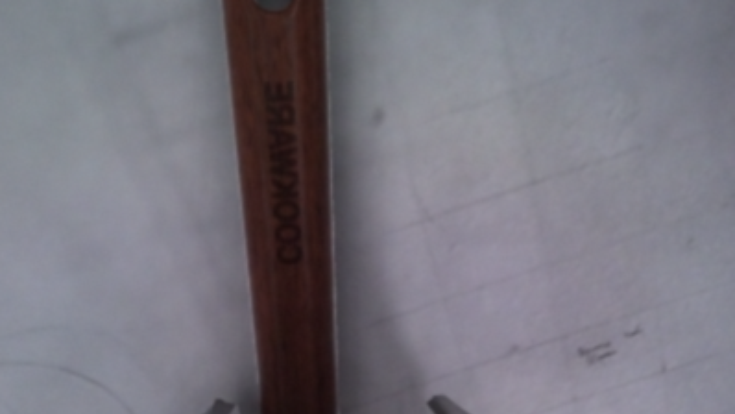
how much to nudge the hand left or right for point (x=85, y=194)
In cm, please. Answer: Best guess: 4.8 cm left.
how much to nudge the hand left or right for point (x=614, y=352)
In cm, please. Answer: Best guess: 7.2 cm right.
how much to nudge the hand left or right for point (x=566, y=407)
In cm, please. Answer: Best guess: 6.2 cm right.
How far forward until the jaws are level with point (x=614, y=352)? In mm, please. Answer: Around 14 mm to go.
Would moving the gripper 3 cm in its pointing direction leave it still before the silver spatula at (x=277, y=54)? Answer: No
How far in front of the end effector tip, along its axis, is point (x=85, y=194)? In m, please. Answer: Point (x=85, y=194) is 0.023 m ahead.
